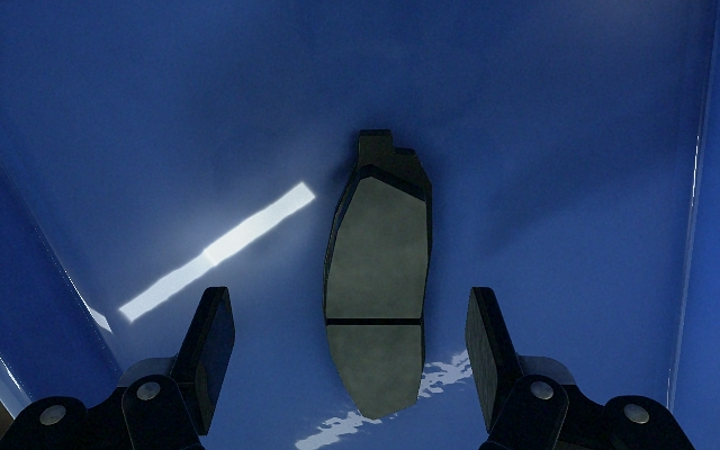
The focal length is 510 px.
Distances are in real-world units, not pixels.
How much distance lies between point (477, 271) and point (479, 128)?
5.2 centimetres

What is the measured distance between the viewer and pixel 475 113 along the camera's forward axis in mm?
154

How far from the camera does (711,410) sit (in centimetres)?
18.9

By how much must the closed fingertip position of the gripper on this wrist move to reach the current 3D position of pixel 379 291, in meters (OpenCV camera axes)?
(0.010, 0.000, 0.002)

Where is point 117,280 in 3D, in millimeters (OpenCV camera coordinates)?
(-87, 20, 185)

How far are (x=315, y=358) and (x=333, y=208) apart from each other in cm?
6.6

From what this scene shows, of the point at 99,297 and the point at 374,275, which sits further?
the point at 99,297

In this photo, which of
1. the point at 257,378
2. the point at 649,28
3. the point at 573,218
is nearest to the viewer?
the point at 649,28

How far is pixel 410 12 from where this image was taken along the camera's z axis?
141 millimetres

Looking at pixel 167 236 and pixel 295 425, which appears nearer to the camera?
pixel 167 236

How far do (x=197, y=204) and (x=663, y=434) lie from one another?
0.142 meters

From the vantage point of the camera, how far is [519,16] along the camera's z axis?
0.463 feet

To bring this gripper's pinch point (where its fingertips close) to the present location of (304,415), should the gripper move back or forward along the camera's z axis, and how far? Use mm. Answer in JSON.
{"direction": "forward", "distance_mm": 52}

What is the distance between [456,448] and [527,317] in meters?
0.075

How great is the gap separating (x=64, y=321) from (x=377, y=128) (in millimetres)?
131

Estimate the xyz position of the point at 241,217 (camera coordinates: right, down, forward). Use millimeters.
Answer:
(-40, -2, 172)

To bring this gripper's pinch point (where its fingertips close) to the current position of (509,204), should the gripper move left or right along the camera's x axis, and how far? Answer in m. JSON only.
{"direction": "right", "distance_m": 0.052}

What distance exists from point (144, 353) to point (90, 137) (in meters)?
0.088

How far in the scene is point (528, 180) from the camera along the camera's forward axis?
164 mm

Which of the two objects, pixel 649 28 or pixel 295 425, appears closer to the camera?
pixel 649 28

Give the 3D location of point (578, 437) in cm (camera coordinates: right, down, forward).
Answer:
(4.7, 4.5, 10.9)

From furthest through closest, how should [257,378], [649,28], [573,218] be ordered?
[257,378], [573,218], [649,28]

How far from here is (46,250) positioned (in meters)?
0.178

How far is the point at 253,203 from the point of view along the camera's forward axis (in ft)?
0.556

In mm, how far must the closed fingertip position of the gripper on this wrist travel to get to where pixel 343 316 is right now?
12

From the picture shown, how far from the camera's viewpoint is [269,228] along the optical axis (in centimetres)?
17.4

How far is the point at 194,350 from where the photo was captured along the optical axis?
0.128m
